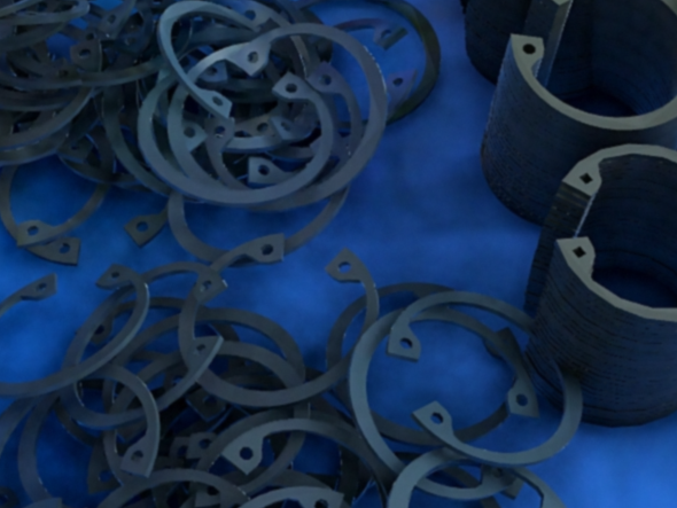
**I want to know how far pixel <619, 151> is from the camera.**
0.385m

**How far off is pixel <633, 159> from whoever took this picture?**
0.387m

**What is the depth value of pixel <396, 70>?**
0.443m

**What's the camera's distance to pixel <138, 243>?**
0.425m

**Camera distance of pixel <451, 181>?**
0.428m

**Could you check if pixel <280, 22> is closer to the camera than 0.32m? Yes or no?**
no

